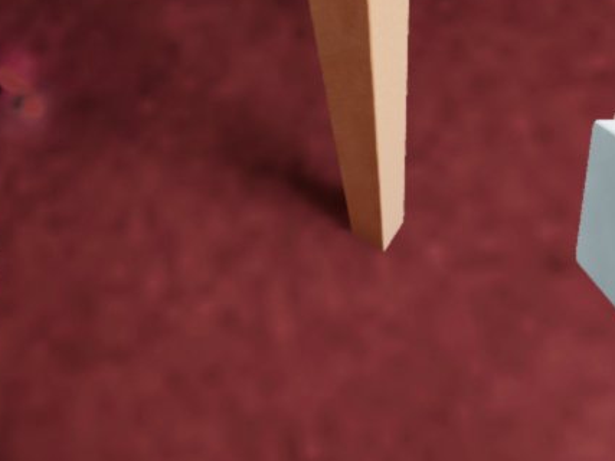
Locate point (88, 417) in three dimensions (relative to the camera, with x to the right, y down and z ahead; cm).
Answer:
(-25.5, 21.7, 88.2)

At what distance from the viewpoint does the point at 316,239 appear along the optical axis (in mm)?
916

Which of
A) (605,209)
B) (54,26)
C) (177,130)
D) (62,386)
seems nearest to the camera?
(605,209)

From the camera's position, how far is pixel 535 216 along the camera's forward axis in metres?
0.895

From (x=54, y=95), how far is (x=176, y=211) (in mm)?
249

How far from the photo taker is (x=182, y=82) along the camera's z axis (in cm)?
100.2

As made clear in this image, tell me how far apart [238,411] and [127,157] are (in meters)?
0.355

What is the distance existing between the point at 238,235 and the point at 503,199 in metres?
0.318

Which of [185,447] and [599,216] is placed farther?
[185,447]

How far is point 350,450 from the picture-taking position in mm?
839

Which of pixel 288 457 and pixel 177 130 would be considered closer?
pixel 288 457

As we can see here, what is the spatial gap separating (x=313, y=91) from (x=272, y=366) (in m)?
0.352

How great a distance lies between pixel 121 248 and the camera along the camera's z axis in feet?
3.086

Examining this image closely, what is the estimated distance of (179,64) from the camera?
101.1cm

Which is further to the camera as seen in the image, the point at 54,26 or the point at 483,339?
the point at 54,26

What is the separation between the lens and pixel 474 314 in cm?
86.9

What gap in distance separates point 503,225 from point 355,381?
9.81 inches

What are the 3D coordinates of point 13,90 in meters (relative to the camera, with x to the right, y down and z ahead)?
(-0.402, -0.192, 1.028)

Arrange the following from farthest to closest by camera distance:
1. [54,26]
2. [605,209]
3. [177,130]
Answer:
[54,26] → [177,130] → [605,209]

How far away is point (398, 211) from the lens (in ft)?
2.762

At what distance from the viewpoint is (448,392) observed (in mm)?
847

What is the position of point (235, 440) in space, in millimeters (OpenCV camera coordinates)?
(-81, 235, 856)

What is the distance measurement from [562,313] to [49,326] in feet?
1.968
